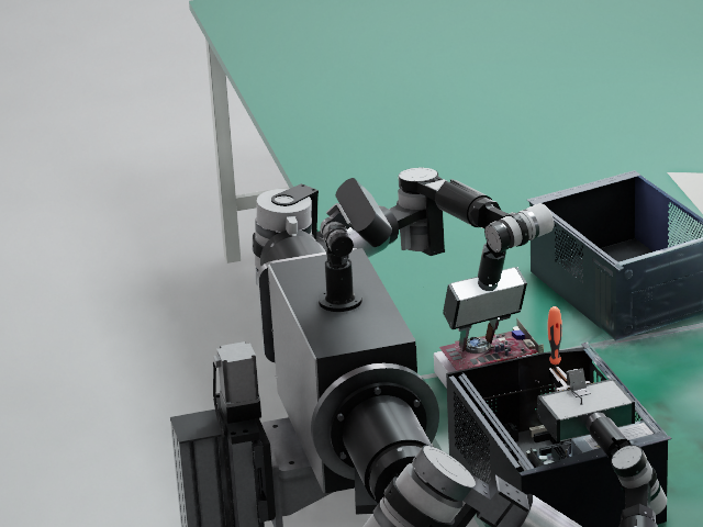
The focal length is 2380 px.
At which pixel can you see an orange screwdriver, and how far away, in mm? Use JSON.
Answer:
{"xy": [556, 336], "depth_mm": 4034}

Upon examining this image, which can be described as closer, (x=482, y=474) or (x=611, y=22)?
(x=482, y=474)

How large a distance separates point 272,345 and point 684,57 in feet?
6.834

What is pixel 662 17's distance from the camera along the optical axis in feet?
19.792

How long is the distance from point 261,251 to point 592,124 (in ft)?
4.957

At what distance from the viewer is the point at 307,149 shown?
17.885ft

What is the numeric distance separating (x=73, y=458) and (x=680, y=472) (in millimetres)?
1977

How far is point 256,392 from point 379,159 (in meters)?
1.614

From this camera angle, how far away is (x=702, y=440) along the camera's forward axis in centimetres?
430.1

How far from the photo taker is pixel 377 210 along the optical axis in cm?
374.2

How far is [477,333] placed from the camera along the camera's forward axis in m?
4.681

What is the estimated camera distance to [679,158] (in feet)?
17.443

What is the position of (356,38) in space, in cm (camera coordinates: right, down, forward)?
(1.2, -56.7, 600.5)

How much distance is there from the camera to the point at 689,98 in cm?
559.5

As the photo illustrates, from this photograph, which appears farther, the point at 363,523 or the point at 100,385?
the point at 100,385

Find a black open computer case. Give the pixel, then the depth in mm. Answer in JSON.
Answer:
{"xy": [593, 235], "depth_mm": 4924}

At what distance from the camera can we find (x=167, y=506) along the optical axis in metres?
5.537

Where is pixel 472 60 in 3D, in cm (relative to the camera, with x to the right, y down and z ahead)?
(29.9, -49.9, 584.8)

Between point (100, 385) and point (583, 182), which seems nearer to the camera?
point (583, 182)
